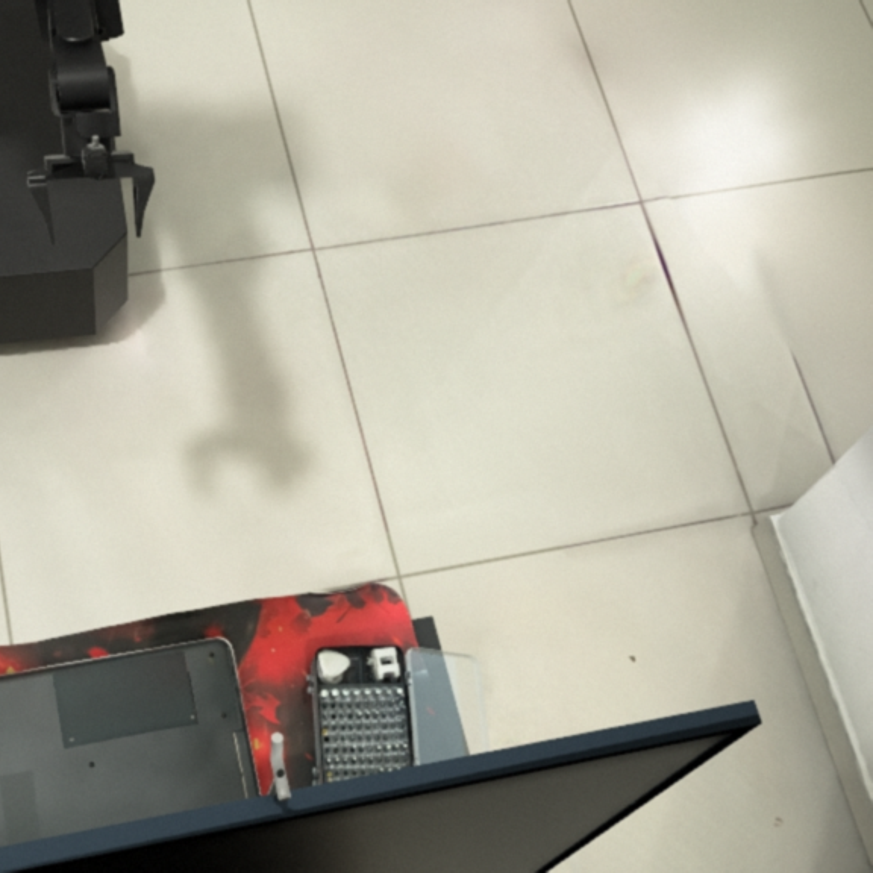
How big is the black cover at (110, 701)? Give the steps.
Actual size ≈ 13.4 cm
Opposite edges: (57, 711), (190, 687)
Apparent size = √((190 − 57)² + (711 − 687)²) = 135 px
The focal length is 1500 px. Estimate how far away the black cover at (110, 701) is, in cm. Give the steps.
Depth = focal length × actual size / apparent size = 1500 × 13.4 / 135 = 148.9 cm
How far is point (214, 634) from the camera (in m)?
1.564
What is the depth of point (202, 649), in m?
1.531
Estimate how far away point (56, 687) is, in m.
1.499
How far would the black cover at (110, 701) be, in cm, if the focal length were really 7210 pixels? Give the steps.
Depth = focal length × actual size / apparent size = 7210 × 13.4 / 135 = 715.7 cm
